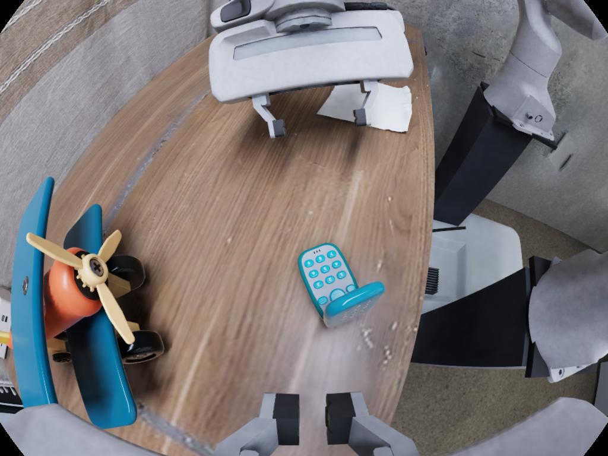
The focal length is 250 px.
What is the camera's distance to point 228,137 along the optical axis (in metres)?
0.376

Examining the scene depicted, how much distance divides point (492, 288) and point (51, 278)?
0.559 metres

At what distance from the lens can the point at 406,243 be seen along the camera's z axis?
279mm

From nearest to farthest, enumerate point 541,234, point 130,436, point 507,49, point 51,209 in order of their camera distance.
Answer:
point 130,436 < point 51,209 < point 507,49 < point 541,234

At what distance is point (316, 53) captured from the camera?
0.623 ft

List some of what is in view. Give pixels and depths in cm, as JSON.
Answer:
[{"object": "teal flip phone", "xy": [332, 288], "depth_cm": 24.6}]

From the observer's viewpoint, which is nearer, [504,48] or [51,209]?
[51,209]

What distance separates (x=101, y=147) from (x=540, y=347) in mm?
858

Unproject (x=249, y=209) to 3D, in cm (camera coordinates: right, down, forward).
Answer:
(-6.9, -2.3, 31.0)

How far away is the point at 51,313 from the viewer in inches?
4.78

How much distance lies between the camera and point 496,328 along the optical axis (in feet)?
0.919

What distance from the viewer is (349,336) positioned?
0.773 ft

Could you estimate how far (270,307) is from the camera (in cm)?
25.3

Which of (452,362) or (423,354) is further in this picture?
(423,354)

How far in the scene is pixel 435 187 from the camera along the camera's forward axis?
76.8cm

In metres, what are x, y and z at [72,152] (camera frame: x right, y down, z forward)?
(-0.537, -0.175, 0.381)

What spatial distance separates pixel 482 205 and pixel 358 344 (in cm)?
151.4

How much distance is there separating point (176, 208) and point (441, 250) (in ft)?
2.731
